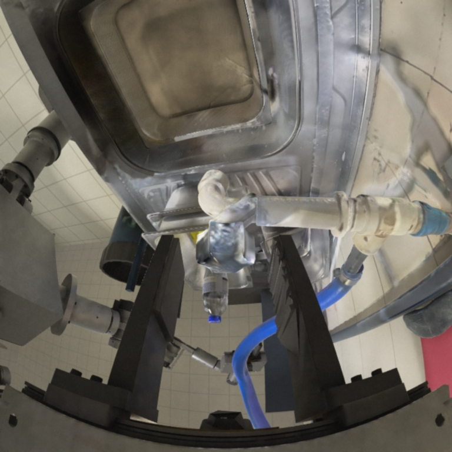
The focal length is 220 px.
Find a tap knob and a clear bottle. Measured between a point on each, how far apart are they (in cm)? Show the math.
Tap knob: pixel (229, 243), depth ~ 10.9 cm
Clear bottle: pixel (210, 299), depth ~ 50.6 cm
Offset across the image ~ 16.9 cm
Depth offset = 50.6 - 10.9 = 39.7 cm
Total distance = sqrt(offset across the image**2 + depth offset**2) = sqrt(16.9**2 + 39.7**2) = 43.1 cm
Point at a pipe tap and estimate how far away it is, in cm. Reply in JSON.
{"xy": [339, 216], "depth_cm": 11.9}
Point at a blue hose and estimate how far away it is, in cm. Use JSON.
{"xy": [251, 406], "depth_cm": 22.9}
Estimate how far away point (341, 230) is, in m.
0.121
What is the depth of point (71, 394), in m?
0.039
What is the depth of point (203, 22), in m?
0.280
